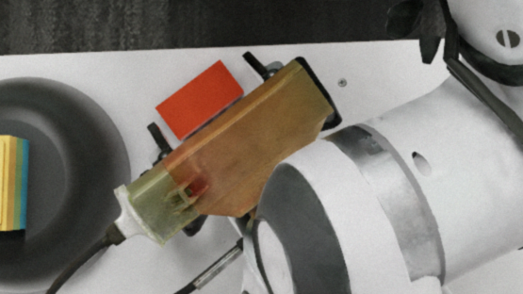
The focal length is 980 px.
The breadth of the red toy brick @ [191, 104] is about 3 centimeters.
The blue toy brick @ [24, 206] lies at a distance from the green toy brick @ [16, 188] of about 3 centimeters.
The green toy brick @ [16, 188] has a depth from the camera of 68 centimeters.
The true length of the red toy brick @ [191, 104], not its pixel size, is 6 centimeters.
